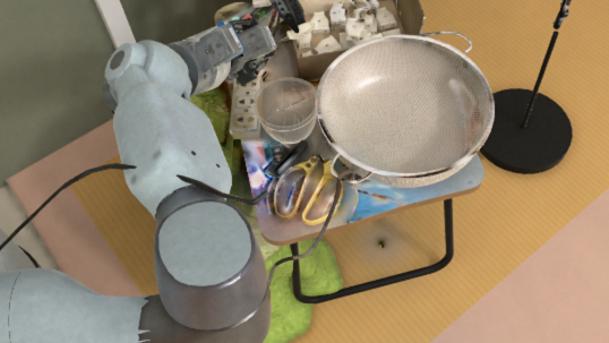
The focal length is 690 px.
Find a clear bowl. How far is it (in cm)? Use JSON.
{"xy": [269, 108], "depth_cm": 118.2}
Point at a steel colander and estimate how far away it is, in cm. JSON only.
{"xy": [380, 117], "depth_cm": 118.2}
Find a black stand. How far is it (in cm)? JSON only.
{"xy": [540, 136], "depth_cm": 151.7}
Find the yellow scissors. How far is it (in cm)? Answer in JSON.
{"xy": [327, 151], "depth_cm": 114.5}
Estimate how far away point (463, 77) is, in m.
1.177
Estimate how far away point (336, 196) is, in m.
0.997
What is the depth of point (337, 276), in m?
1.341
